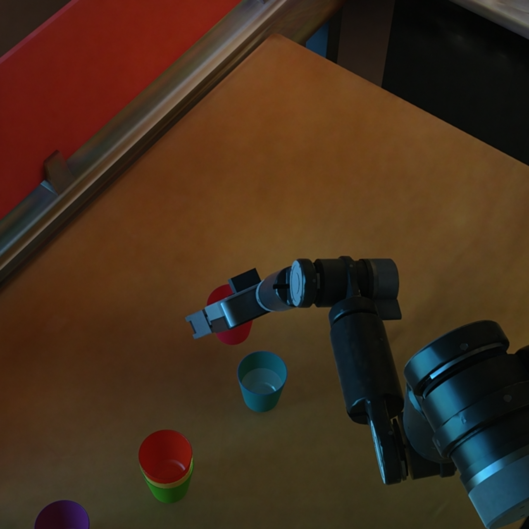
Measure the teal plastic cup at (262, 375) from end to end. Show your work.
Physical size ≈ 9.8 cm
Endpoints: (256, 351), (272, 409)
Size in pixels = sqrt((272 - 256)^2 + (409 - 351)^2) = 60 px
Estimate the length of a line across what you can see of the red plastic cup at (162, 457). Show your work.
Physical size ≈ 8.1 cm
Endpoints: (142, 468), (190, 444)
Size in pixels = sqrt((190 - 142)^2 + (468 - 444)^2) = 54 px
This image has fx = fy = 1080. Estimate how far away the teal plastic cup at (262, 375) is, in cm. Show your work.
Depth = focal length * physical size / size in pixels = 1080 * 9.8 / 60 = 176.4 cm
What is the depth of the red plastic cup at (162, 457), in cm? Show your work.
Depth = focal length * physical size / size in pixels = 1080 * 8.1 / 54 = 162.0 cm
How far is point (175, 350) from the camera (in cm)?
179.3
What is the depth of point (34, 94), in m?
1.737
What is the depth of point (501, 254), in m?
1.919
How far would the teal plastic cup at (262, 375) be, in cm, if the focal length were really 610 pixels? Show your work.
Depth = focal length * physical size / size in pixels = 610 * 9.8 / 60 = 99.6 cm
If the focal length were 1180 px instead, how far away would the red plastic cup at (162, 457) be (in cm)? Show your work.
Depth = focal length * physical size / size in pixels = 1180 * 8.1 / 54 = 177.0 cm
